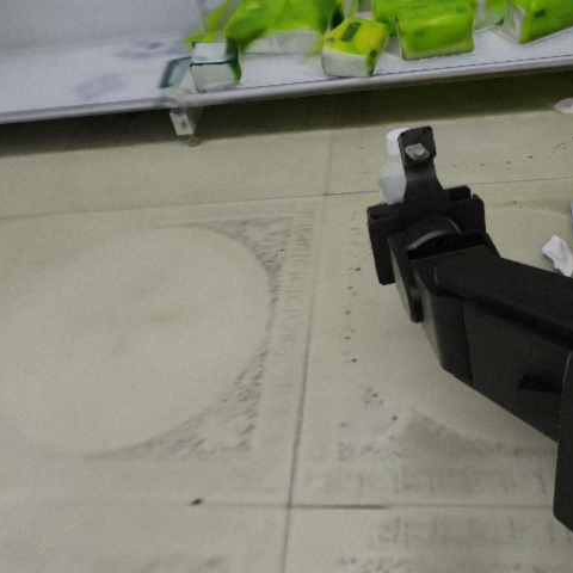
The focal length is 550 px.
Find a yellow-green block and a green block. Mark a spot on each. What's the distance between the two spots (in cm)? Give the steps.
Yellow-green block: at (358, 49), depth ≈ 87.6 cm
Green block: at (417, 35), depth ≈ 87.1 cm
Gap in the image plane ≈ 9.5 cm
Depth gap = 87.6 - 87.1 = 0.5 cm
Total distance = √(gap in the image plane² + depth gap²) = √(9.5² + 0.5²) = 9.5 cm
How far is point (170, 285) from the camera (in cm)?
79.3
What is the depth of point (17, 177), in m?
1.07
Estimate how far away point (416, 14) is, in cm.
88.5
